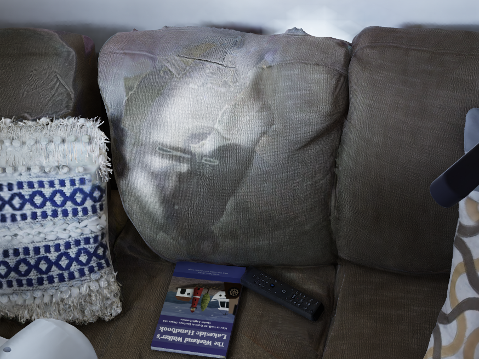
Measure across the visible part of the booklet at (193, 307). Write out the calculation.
Physical span ≈ 15.8 cm
Edges: (164, 300), (235, 317)
Span in pixels = √((235 - 164)² + (317 - 300)²) = 73 px
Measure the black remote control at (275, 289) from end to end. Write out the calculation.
Physical span ≈ 18.1 cm
Edges: (243, 273), (321, 313)
Span in pixels = √((321 - 243)² + (313 - 273)²) = 88 px
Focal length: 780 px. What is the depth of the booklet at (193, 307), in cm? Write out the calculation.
Distance = focal length × physical span / span in pixels = 780 × 15.8 / 73 = 168.8 cm
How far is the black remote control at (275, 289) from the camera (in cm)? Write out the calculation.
Distance = focal length × physical span / span in pixels = 780 × 18.1 / 88 = 160.4 cm
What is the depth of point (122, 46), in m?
1.637
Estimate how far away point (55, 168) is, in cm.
158.1
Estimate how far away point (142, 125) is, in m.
1.602
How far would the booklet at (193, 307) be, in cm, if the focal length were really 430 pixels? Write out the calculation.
Distance = focal length × physical span / span in pixels = 430 × 15.8 / 73 = 93.1 cm
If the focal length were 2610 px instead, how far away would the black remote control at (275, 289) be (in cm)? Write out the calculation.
Distance = focal length × physical span / span in pixels = 2610 × 18.1 / 88 = 536.8 cm
